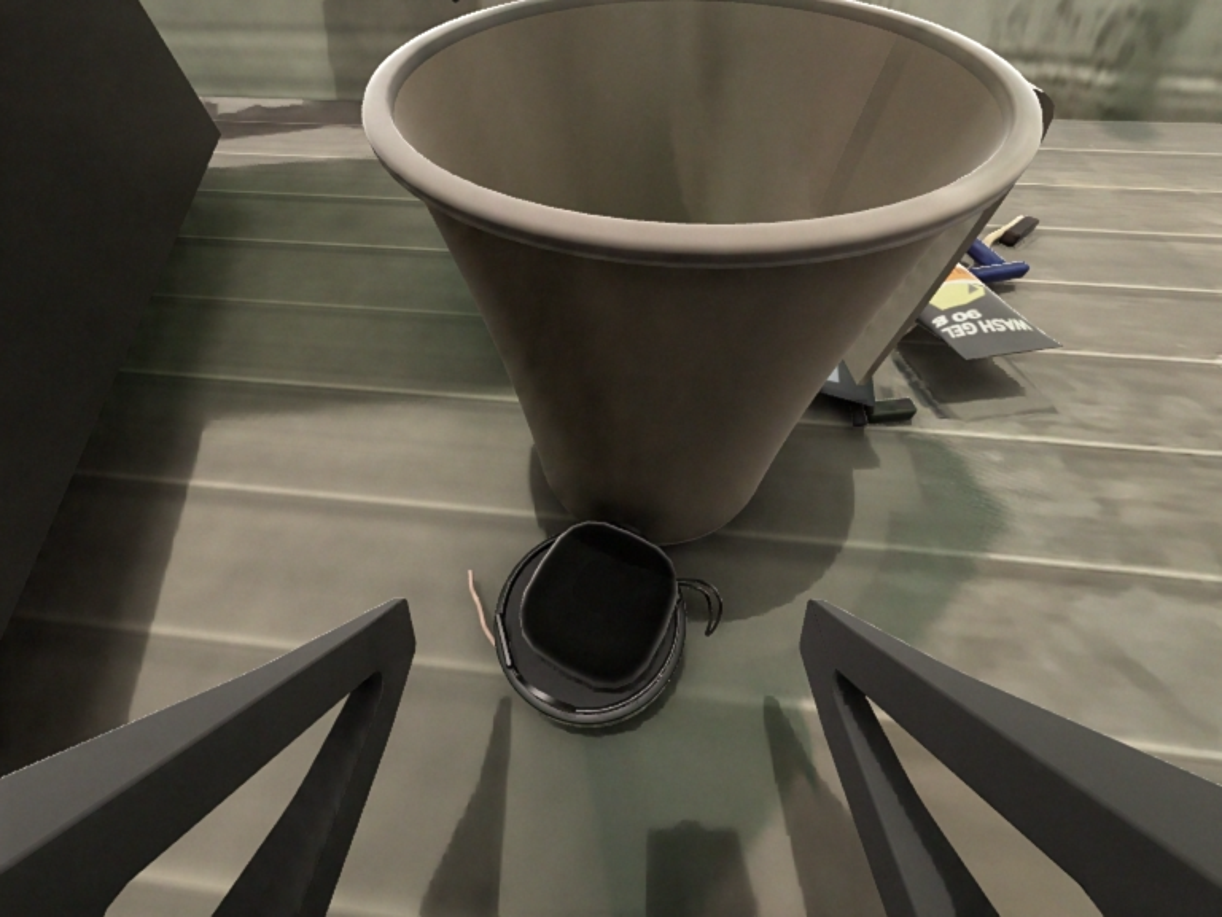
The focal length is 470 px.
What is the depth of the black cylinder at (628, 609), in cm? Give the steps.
Real size ≈ 6.8 cm
Edges: (501, 665), (700, 579)
Apparent size = √((700 − 501)² + (665 − 579)²) = 217 px
Distance from the camera = focal length × real size / apparent size = 470 × 6.8 / 217 = 14.7 cm
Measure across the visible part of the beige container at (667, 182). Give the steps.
Real size ≈ 12.8 cm
Edges: (487, 325), (998, 56)
Apparent size = √((998 − 487)² + (325 − 56)²) = 577 px
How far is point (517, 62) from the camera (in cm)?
13.9
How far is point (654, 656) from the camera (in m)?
0.151
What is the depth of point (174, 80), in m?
0.283
